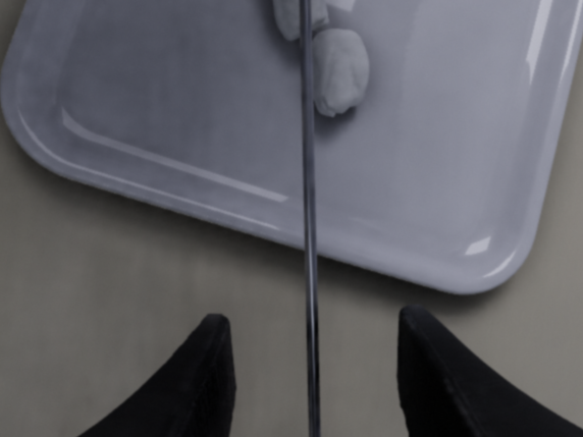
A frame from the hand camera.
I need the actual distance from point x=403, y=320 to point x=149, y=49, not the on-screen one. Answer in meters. About 0.124 m, straight-line.
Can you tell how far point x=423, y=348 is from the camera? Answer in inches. It's about 3.7 in away.
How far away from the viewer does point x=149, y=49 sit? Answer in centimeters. Around 16.8 cm.
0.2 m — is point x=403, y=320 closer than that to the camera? yes
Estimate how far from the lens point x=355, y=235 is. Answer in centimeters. Approximately 17.7 cm.
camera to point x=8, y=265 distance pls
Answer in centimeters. I'd estimate 16.3 cm.
